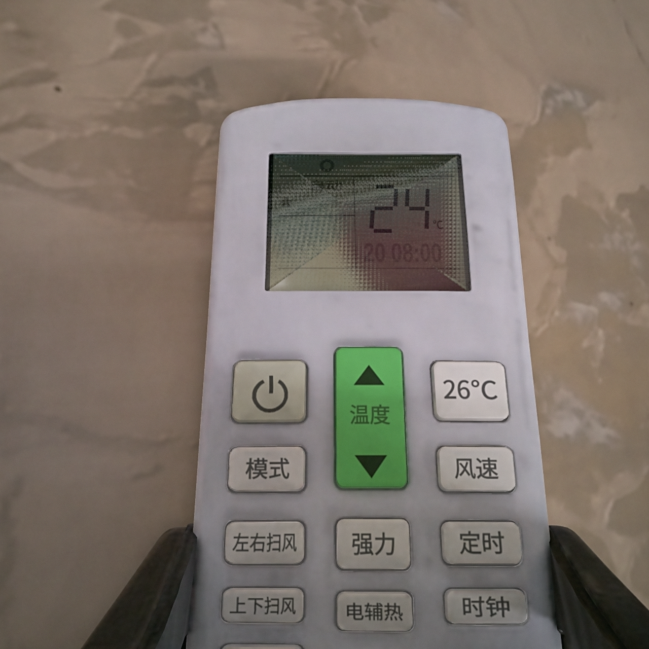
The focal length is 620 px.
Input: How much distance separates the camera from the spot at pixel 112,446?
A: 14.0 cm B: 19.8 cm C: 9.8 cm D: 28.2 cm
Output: A
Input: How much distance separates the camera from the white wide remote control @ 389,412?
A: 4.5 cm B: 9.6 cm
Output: B
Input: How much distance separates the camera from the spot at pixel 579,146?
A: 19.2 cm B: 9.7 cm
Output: A
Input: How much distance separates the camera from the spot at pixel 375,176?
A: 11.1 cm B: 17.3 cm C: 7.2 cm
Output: A
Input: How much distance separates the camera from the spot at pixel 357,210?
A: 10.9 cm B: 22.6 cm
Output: A
